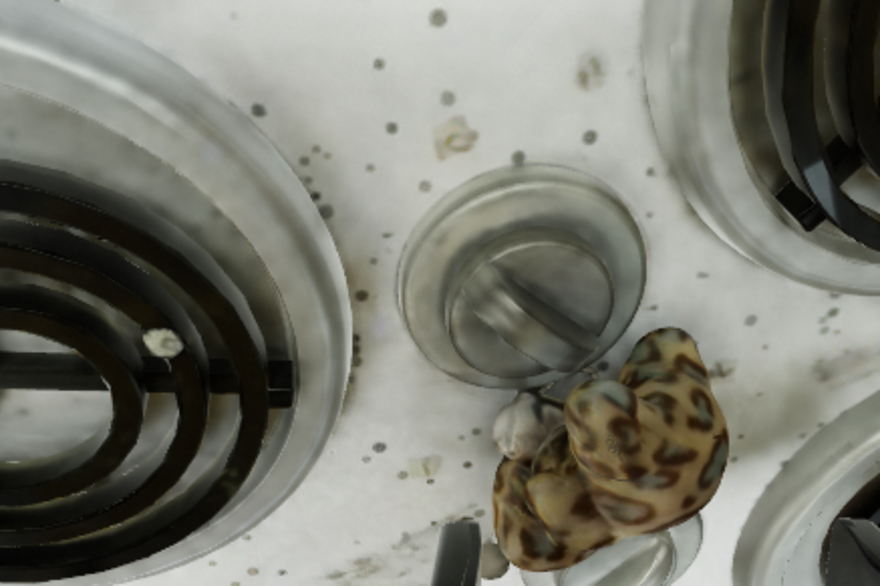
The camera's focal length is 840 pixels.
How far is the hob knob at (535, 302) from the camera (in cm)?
17.5
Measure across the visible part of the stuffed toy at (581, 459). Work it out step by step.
Real size ≈ 5.3 cm
Edges: (491, 495), (720, 406)
Apparent size = sqrt((720 - 491)^2 + (495 - 406)^2) = 246 px
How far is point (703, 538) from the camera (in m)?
0.249
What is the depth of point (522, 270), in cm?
16.5
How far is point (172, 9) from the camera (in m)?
0.135
